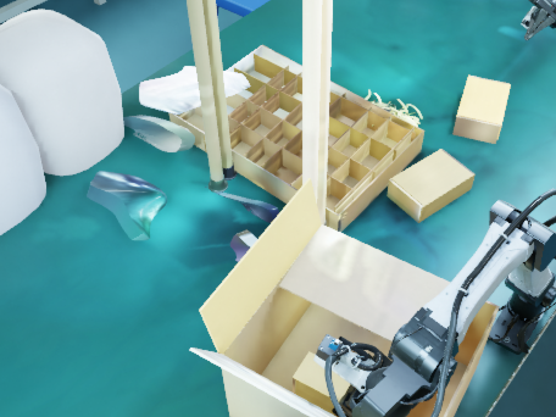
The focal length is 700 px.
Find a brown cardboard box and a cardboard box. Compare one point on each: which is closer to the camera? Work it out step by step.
Brown cardboard box: at (412, 184), depth ≈ 155.4 cm
Cardboard box: at (477, 111), depth ≈ 172.2 cm
Comparison: 155.4 < 172.2
Closer: brown cardboard box
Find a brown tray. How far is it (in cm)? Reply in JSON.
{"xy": [359, 201], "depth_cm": 152.4}
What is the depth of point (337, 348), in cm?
102.7
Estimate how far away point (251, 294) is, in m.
1.108
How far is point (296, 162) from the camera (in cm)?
160.6
